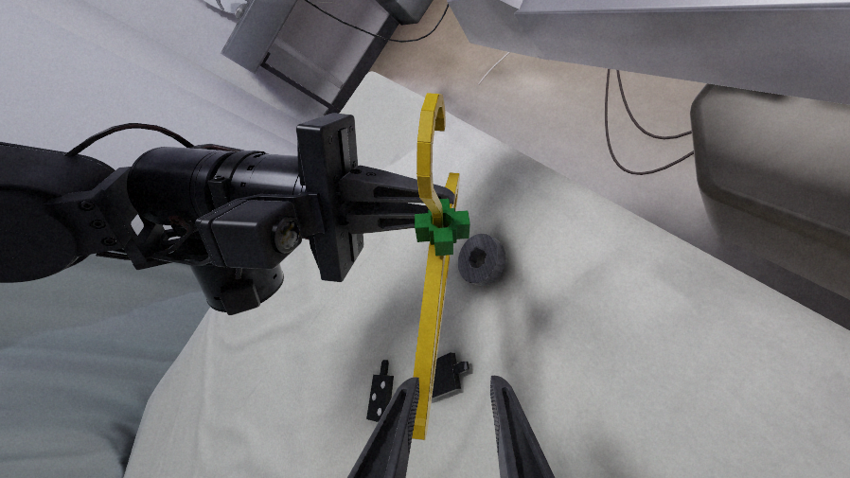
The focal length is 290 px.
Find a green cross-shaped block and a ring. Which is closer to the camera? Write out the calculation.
Green cross-shaped block: pixel (462, 221), depth ≈ 16.1 cm
Ring: pixel (494, 270), depth ≈ 27.4 cm
Depths: 16.1 < 27.4
Answer: green cross-shaped block
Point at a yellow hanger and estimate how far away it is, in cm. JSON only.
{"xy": [434, 286], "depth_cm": 16.1}
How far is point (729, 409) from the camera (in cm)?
16.0
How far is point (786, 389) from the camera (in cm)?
15.0
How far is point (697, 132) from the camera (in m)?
0.356
